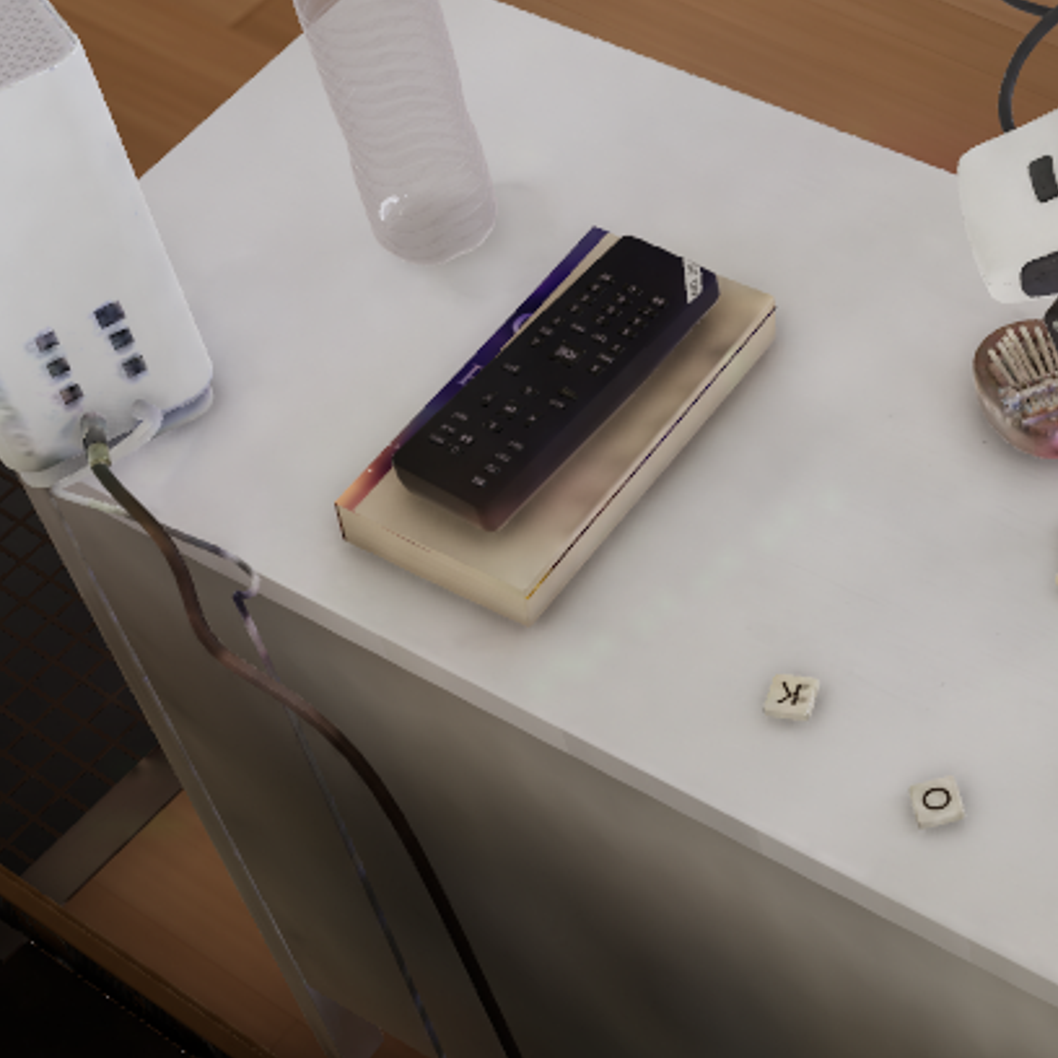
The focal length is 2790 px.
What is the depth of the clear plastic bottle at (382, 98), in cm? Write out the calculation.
True size ~ 5.9 cm
Edge pixels: (334, 113), (458, 76)
Size in pixels = sqrt((458 - 334)**2 + (113 - 76)**2) = 129 px
Distance from the camera = focal length * true size / size in pixels = 2790 * 5.9 / 129 = 127.6 cm
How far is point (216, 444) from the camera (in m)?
1.283
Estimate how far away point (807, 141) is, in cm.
138.2
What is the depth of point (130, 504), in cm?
122.3
